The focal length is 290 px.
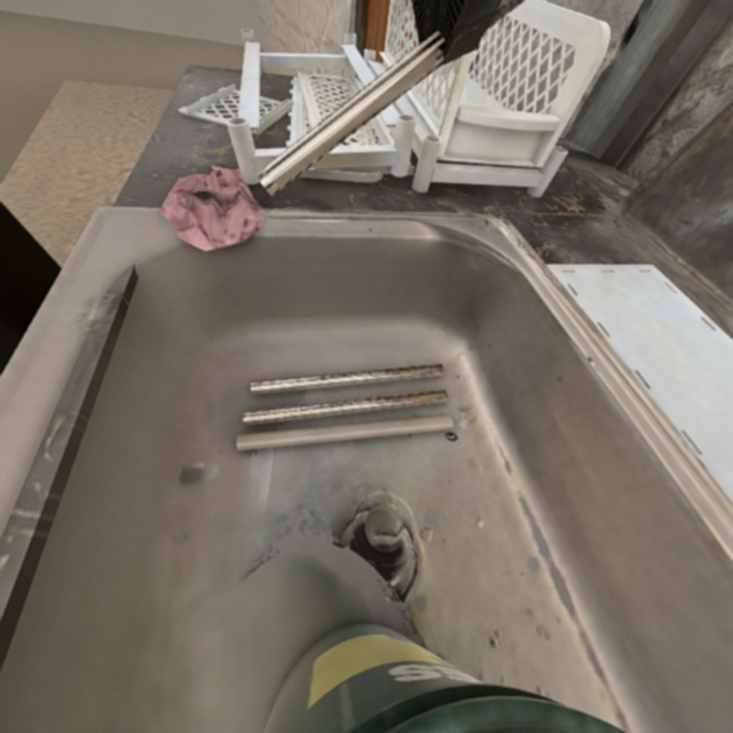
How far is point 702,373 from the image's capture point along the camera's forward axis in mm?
243

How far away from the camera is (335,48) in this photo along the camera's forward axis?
1.42 m

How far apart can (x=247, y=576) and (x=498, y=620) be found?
0.716 ft

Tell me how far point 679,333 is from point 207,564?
47.2 centimetres

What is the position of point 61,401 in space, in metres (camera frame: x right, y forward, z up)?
(-0.176, 0.166, -0.020)

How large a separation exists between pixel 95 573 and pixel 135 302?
0.19 metres

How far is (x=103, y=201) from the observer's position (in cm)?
144.2

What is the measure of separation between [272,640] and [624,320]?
0.41 meters

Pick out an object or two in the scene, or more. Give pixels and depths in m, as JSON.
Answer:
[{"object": "metallic pole", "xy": [324, 136], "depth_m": 0.182}, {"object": "pink crumpled cloth", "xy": [219, 213], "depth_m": 0.262}, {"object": "white panel", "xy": [702, 381], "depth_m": 0.238}]

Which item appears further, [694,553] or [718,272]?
[718,272]

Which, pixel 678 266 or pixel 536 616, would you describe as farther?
pixel 678 266

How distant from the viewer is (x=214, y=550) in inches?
9.76

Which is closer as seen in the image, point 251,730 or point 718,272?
point 251,730

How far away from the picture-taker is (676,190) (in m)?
0.34

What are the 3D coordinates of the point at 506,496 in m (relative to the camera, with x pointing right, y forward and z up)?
(0.147, 0.300, -0.136)

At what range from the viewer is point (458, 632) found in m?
0.24

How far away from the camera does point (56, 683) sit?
14.5 cm

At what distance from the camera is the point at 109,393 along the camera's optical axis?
202mm
